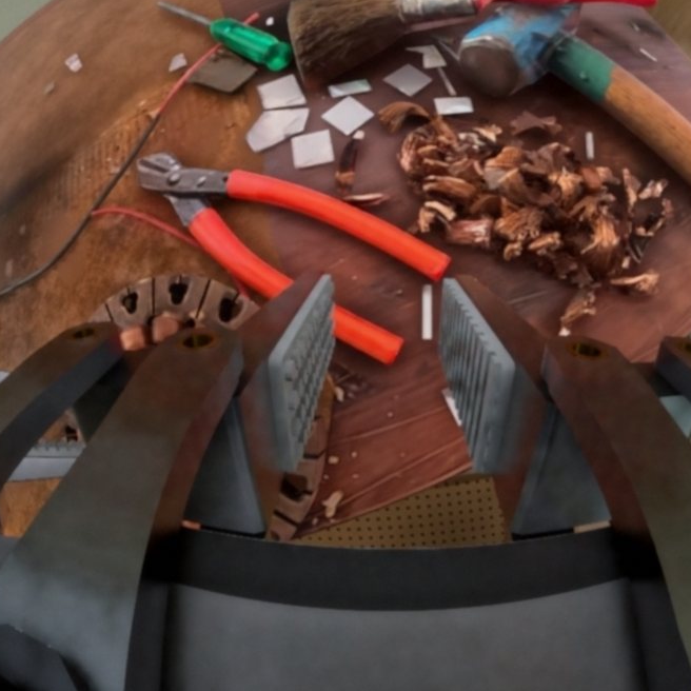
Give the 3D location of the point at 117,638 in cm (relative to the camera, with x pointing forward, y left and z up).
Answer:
(1.3, 1.1, -1.4)

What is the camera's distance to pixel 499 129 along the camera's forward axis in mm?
162

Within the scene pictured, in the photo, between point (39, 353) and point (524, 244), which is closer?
point (39, 353)

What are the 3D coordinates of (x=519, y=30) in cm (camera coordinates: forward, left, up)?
(13.0, -8.2, 15.7)

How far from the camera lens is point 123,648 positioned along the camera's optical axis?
0.040 ft

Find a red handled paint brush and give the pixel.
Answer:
(334,16)

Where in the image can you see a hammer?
(519, 50)

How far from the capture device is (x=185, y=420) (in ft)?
0.10

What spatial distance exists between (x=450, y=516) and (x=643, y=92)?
44.3 centimetres

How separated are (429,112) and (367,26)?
60 millimetres

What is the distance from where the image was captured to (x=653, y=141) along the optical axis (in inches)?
5.41

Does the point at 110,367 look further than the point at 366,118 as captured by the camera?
No

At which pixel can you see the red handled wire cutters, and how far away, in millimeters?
(204, 222), 157 millimeters

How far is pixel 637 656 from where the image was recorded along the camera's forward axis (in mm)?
12

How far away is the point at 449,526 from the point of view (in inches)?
16.13

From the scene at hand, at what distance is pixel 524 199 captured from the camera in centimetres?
15.0

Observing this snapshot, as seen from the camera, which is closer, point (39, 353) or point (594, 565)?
point (594, 565)

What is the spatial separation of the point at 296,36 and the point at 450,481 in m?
0.45

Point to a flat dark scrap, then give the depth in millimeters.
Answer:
(223, 72), 178 millimeters

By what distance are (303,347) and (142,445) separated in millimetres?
40

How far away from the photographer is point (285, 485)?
14.2cm
